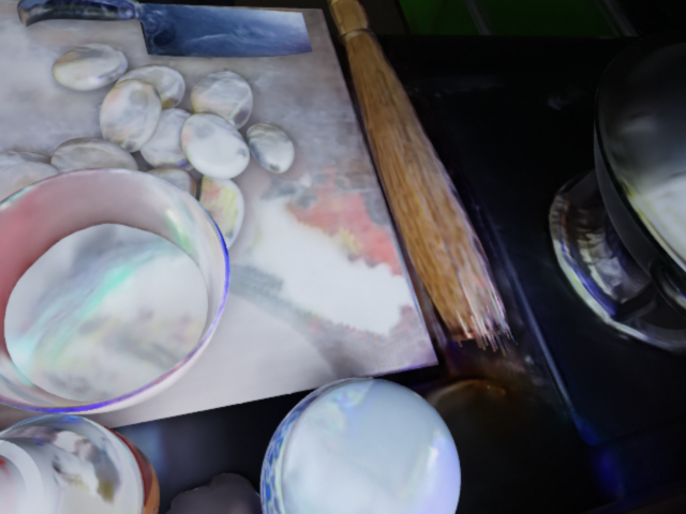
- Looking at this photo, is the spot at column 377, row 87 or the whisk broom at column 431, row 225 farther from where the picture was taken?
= spot at column 377, row 87
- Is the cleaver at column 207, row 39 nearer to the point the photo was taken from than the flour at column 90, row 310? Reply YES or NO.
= NO
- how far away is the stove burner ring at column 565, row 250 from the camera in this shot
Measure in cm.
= 51.0
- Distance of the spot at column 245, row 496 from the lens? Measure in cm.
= 34.4
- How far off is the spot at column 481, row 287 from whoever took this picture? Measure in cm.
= 44.8
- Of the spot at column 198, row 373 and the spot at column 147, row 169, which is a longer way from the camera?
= spot at column 147, row 169
